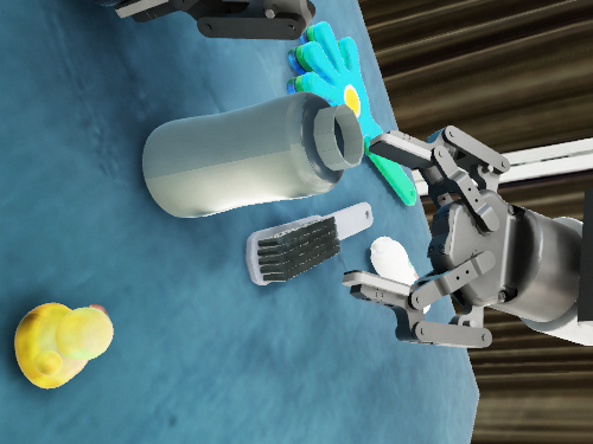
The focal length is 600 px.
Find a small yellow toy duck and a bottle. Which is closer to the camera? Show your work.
Small yellow toy duck: pixel (56, 359), depth ≈ 26.4 cm
Bottle: pixel (220, 156), depth ≈ 33.2 cm
Compare the depths: 26.4 < 33.2
Closer to the camera: small yellow toy duck
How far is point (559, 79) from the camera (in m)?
0.991
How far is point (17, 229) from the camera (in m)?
0.283
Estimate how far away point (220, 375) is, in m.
0.393
